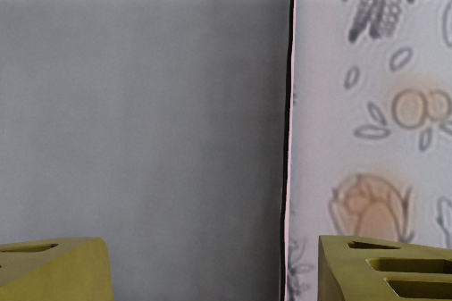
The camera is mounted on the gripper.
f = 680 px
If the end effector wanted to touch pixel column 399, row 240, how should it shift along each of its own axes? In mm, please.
right: 35 millimeters, down: 21 millimeters, forward: 46 millimeters
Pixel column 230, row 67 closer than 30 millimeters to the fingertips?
no
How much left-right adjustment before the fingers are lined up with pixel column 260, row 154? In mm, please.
right: 5 millimeters
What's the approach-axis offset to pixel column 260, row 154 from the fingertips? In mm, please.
about 54 millimeters
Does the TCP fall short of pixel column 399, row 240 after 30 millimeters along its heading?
yes
